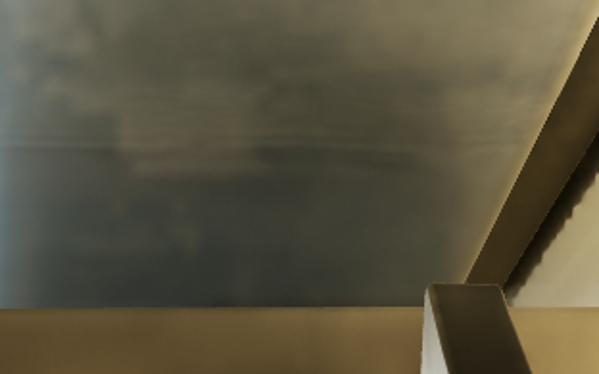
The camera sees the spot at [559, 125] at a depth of 34.8cm.
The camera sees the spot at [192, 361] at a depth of 18.1cm.
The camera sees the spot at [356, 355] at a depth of 18.2cm.
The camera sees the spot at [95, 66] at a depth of 28.3cm.
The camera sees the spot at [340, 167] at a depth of 34.5cm.
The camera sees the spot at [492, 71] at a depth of 28.5cm.
